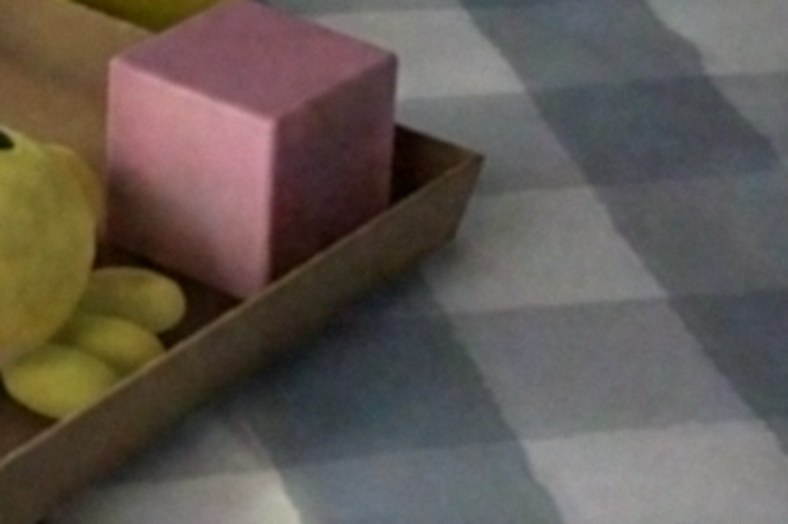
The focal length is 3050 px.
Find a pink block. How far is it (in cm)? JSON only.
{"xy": [231, 194], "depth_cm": 69.1}
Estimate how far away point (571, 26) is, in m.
0.842
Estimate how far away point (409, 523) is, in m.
0.629
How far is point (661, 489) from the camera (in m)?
0.641
